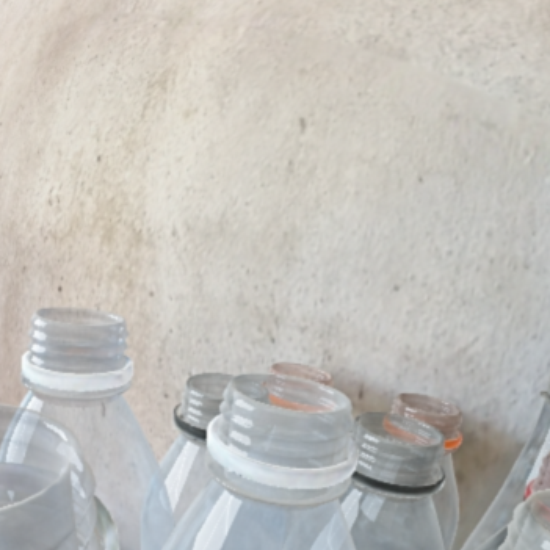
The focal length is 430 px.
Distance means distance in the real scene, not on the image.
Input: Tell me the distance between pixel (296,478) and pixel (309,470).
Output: 0.3 centimetres.
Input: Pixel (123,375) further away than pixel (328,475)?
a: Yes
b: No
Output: a
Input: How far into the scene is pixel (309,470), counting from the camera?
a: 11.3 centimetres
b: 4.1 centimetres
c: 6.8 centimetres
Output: c
